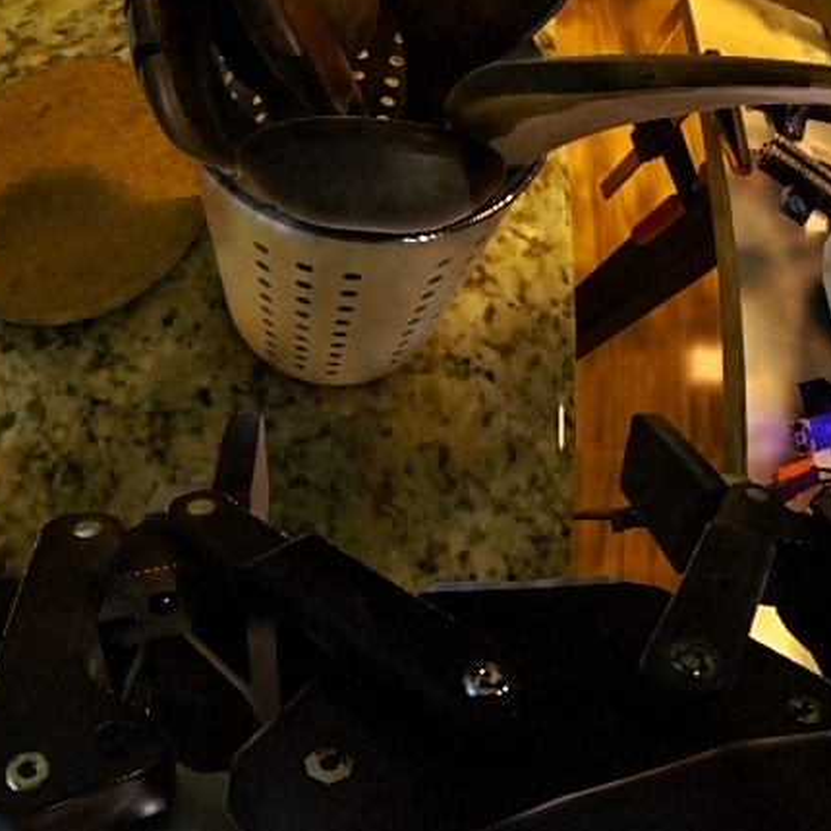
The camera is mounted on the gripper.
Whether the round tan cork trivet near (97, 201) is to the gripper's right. No.
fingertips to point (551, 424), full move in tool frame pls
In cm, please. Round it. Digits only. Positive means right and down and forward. 9, 8, 18
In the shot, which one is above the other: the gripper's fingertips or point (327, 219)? Point (327, 219).
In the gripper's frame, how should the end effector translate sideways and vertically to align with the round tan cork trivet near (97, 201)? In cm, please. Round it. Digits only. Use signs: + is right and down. -15, -3
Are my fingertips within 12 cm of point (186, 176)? No.
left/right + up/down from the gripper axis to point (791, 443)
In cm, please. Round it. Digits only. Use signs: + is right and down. 30, 12
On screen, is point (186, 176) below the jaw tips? No.
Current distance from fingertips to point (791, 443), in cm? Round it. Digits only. 39
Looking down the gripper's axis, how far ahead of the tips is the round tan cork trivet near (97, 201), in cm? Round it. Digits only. 23
